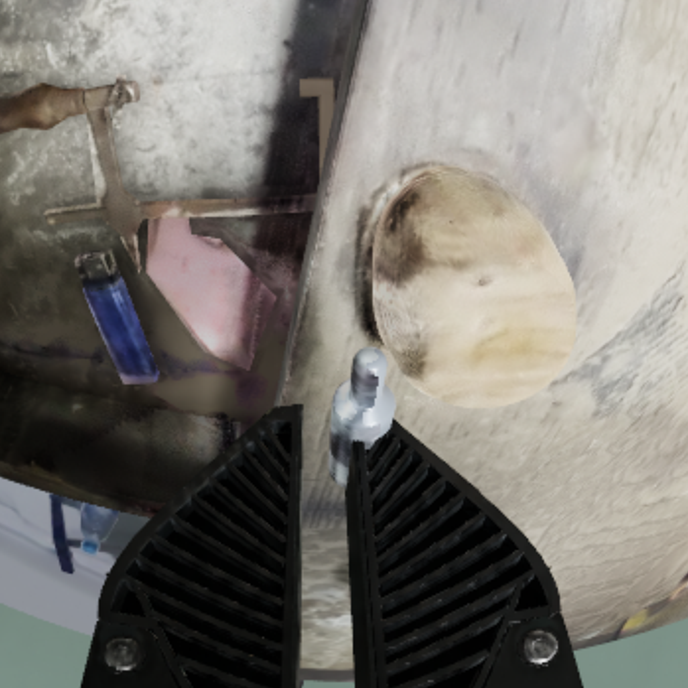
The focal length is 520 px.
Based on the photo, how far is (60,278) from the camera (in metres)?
0.270

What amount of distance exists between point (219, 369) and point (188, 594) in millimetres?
257

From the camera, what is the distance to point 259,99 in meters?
0.216

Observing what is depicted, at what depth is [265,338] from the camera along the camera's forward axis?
30.0cm

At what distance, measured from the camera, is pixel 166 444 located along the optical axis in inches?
12.50

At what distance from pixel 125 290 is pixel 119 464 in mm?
109

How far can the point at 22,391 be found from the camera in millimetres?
310

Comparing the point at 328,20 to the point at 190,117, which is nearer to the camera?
the point at 328,20

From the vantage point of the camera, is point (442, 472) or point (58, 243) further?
point (58, 243)

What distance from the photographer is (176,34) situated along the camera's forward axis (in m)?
0.193

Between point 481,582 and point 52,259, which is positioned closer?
point 481,582

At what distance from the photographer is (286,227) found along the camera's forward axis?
257 mm

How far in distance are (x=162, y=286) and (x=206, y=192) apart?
62mm

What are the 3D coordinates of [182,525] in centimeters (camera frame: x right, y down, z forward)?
(-2.1, 2.6, 6.8)

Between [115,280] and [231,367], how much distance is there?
0.289ft

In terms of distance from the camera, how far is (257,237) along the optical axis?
0.260 m

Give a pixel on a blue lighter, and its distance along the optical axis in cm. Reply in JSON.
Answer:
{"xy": [138, 355], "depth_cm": 29.1}

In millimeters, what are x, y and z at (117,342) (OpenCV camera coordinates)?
(-129, 4, 284)

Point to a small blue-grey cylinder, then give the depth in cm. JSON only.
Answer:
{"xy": [365, 409], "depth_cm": 7.9}

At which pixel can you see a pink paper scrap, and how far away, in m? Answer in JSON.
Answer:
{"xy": [223, 286], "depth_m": 0.275}
